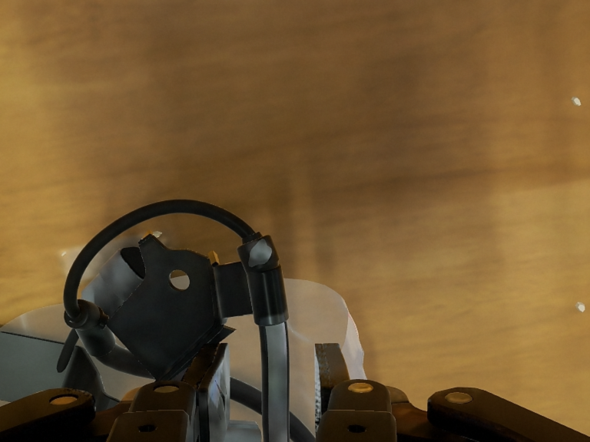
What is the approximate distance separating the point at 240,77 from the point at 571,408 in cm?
18.4

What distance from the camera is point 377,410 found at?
11.3 cm

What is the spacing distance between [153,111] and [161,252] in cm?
5.6

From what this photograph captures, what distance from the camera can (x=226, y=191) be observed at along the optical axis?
0.225 meters

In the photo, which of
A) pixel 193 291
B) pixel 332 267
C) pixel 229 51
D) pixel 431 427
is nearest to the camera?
pixel 431 427

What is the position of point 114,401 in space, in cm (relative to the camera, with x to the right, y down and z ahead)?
(-6.1, 6.1, 21.3)

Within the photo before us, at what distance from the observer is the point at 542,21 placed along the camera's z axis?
0.685ft

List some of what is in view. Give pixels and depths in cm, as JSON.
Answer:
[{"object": "black cable assembly", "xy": [151, 330], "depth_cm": 19.8}]

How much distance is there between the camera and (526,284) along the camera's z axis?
23.7cm

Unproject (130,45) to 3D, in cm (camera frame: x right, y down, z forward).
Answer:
(-5.5, -5.9, 21.0)

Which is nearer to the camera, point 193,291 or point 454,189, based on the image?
point 193,291

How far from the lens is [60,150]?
22.1cm

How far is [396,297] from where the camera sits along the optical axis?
0.781 feet

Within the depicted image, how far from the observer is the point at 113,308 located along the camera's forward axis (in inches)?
8.62

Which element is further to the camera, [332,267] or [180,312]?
[332,267]

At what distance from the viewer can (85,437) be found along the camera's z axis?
115 mm

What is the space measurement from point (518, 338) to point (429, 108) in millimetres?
97

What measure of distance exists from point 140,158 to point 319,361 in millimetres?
108
